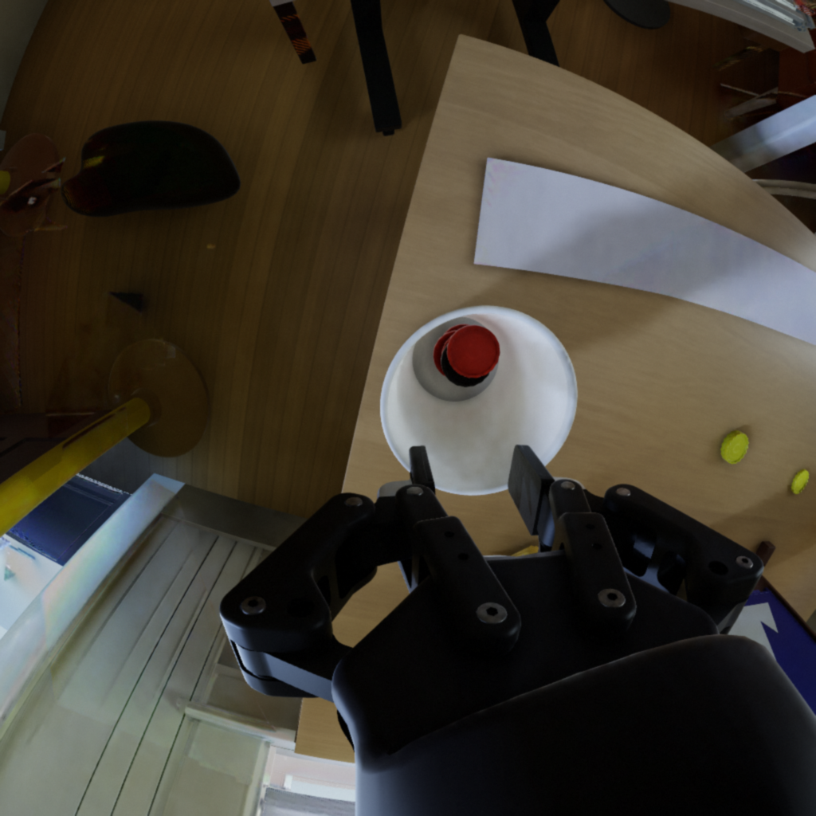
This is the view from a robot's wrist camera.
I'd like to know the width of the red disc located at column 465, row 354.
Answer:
Around 3.2 cm
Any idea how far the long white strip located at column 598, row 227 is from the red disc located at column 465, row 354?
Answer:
Around 14.1 cm
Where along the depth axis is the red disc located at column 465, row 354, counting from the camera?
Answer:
Around 24.6 cm
